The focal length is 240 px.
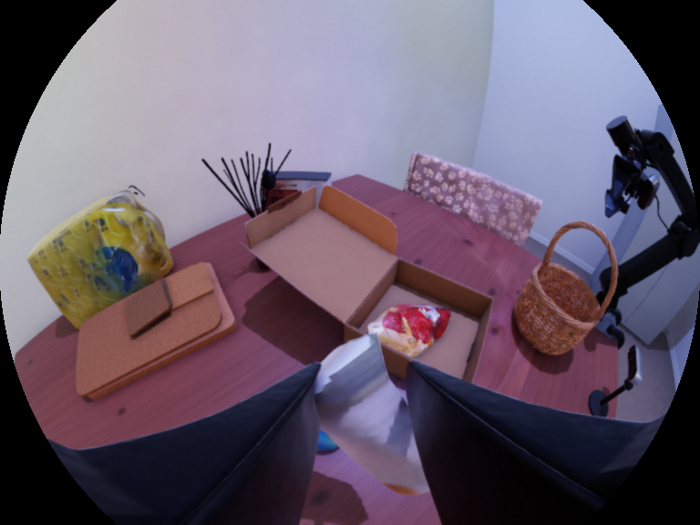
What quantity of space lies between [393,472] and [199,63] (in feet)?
2.694

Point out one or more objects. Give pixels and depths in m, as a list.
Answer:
- patterned cloth [458,196]: 0.735 m
- white packet [379,442]: 0.057 m
- woven basket [549,320]: 0.304 m

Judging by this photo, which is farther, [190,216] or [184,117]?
[190,216]

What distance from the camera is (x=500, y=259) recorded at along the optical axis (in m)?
0.566

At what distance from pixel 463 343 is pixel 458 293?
9.3cm

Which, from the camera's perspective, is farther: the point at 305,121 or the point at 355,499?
the point at 305,121

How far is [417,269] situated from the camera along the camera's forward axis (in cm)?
43.7

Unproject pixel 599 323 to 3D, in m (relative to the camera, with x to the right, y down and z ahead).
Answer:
(0.652, 0.158, 0.375)

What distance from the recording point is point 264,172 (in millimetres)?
395

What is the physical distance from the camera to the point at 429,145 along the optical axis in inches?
56.93

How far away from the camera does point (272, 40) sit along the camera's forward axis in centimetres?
49.2

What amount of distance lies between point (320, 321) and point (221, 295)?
0.198m

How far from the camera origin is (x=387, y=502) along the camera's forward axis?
18.8 centimetres

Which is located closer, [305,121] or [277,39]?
[277,39]

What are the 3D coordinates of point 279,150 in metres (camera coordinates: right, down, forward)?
(-0.244, -0.386, 0.751)

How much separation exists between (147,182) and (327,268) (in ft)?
1.887

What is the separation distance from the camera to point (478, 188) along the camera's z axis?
2.215ft

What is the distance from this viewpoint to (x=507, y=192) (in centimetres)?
61.3
